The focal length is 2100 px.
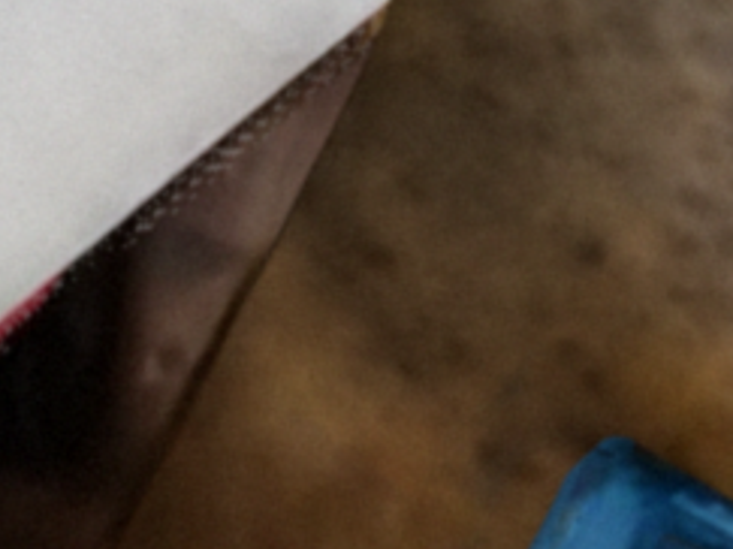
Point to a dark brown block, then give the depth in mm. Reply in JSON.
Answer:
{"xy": [1, 456], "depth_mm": 581}

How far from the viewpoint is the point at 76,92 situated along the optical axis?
58.8 centimetres

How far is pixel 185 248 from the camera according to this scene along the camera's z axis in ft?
1.980

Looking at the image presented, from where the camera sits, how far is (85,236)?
57.6cm

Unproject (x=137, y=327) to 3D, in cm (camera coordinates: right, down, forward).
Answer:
(-6.5, 1.5, 59.5)

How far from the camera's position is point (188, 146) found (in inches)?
23.08

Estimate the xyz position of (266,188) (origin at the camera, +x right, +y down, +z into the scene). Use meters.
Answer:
(-0.029, -0.025, 0.611)

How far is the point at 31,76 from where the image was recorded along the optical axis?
0.588m

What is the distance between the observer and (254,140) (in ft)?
2.036

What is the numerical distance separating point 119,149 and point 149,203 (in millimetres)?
17

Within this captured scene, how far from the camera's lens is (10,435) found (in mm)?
583

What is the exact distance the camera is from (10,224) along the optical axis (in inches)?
22.65
